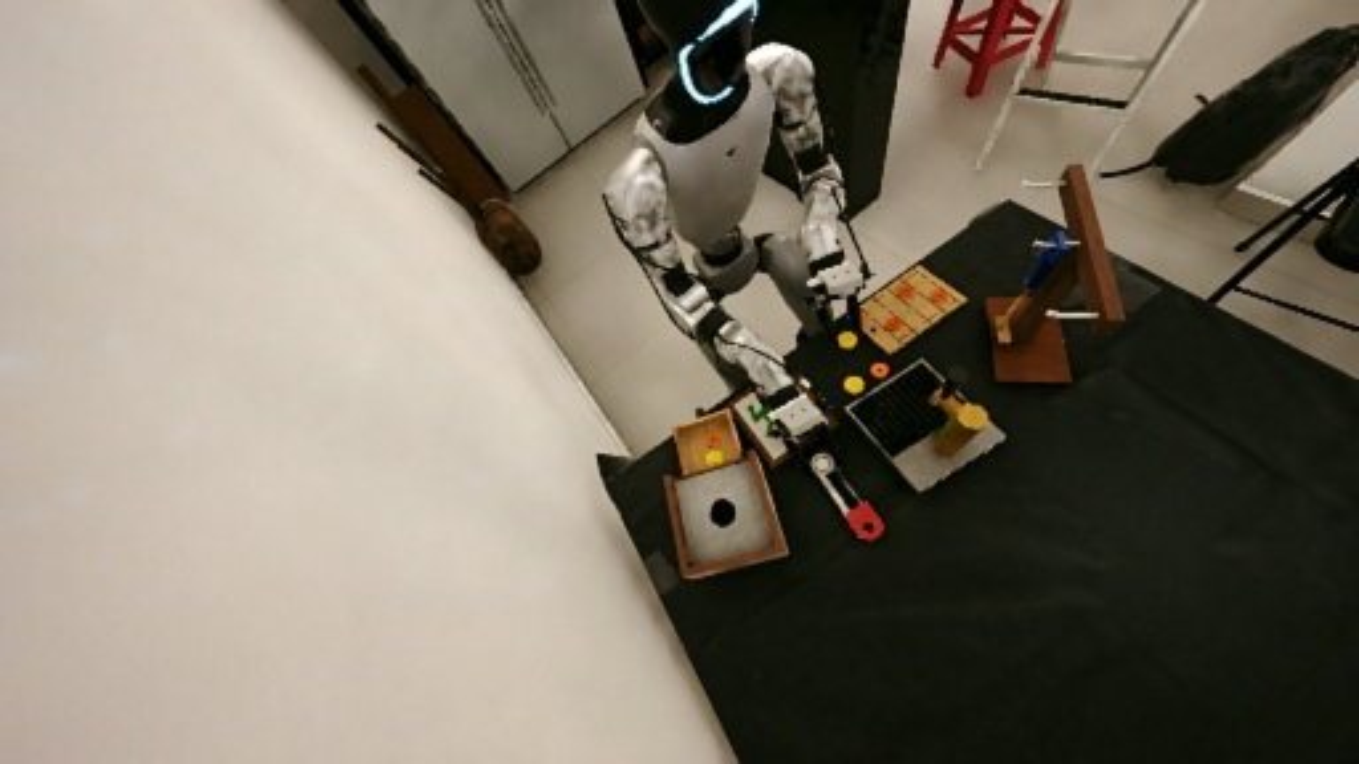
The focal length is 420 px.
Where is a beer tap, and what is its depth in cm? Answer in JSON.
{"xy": [962, 439], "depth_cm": 51.7}
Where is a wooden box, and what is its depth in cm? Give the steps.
Location: (691, 531)
Endpoints: (696, 408), (736, 567)
Span in pixels = √((736 - 696)² + (567 - 408)²) = 164 px
Real span ≈ 26.0 cm
Depth = focal length · real span / span in pixels = 420 · 26.0 / 164 = 66.6 cm
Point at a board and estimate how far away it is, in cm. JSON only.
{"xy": [893, 306], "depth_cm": 73.1}
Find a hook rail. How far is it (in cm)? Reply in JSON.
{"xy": [1020, 356], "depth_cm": 62.7}
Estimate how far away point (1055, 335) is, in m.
0.625
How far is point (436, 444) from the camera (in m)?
0.490
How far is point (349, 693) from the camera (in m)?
0.236
